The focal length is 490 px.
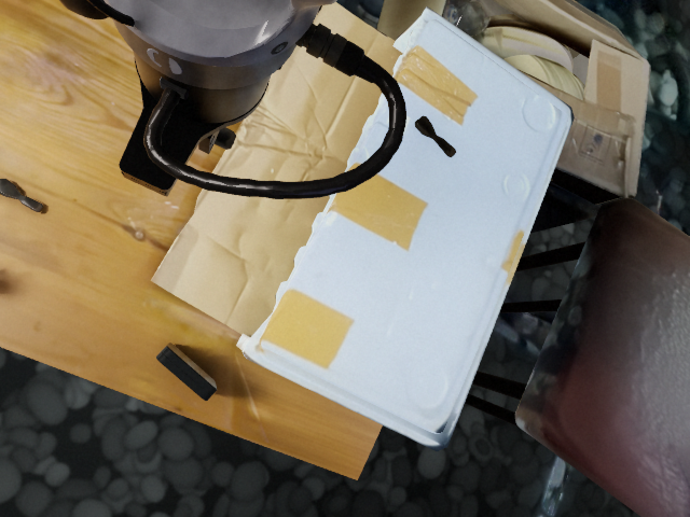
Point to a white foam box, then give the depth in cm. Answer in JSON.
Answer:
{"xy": [371, 297], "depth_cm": 43.6}

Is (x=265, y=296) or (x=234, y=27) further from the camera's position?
(x=265, y=296)

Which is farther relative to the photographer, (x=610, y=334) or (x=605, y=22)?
(x=605, y=22)

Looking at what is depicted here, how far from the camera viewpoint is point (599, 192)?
2.663ft

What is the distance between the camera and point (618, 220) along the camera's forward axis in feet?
2.301

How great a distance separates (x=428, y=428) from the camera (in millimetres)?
439

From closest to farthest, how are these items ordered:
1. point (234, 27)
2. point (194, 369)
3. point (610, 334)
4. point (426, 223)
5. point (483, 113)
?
point (234, 27) → point (194, 369) → point (426, 223) → point (483, 113) → point (610, 334)

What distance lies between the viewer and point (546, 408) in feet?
2.077

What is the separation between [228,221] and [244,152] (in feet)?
0.233

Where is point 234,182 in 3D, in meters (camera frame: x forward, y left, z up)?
(0.197, 0.044, 0.030)

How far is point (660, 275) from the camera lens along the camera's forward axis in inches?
27.62

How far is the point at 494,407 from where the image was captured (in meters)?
1.094

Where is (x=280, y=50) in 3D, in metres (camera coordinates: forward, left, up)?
(0.172, 0.022, 0.073)

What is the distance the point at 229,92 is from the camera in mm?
211

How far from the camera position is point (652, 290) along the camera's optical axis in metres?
0.695

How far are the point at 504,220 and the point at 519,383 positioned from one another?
1.217 ft

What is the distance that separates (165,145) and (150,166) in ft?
0.042

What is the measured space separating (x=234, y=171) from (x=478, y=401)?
899mm
